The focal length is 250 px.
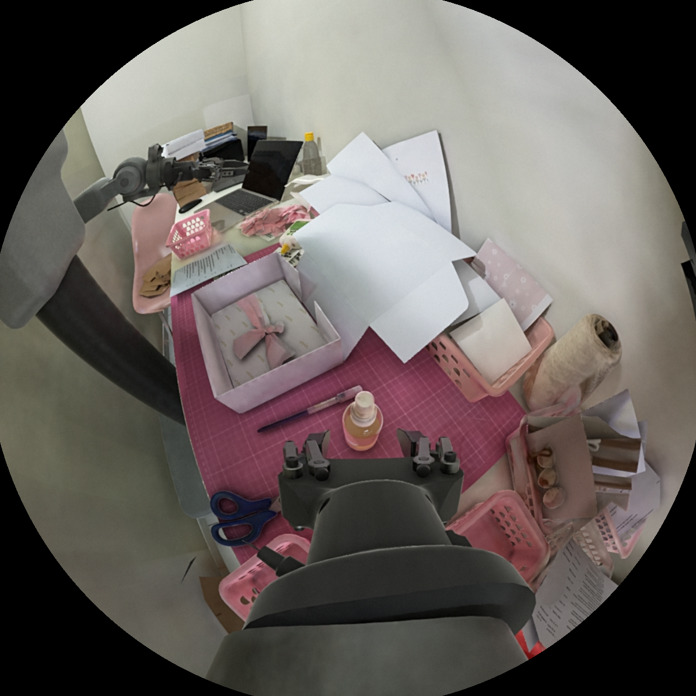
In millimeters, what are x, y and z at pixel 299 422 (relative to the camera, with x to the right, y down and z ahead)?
(-63, 99, 314)

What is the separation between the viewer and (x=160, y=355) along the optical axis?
0.458 metres

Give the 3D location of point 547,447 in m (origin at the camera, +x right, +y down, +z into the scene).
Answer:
(0.209, 0.105, 0.187)

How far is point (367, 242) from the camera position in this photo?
1.257 feet

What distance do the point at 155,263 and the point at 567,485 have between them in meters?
1.673

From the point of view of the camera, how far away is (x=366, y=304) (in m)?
0.341

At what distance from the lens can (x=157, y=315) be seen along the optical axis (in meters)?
1.290

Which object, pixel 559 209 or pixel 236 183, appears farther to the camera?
pixel 236 183

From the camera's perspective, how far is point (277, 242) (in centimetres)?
54.3

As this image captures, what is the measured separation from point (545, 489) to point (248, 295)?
536mm

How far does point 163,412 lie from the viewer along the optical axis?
0.496 m

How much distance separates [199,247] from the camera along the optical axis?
1.785ft

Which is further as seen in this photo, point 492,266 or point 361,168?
point 361,168

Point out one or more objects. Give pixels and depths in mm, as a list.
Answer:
- white folded sheet (363, 266): 367 mm
- cream roll (583, 368): 203 mm
- empty pink basket (479, 523): 224 mm

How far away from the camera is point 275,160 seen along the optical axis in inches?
25.65

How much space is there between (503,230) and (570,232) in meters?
0.117

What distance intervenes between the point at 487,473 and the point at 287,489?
0.289 meters

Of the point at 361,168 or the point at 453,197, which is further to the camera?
the point at 361,168
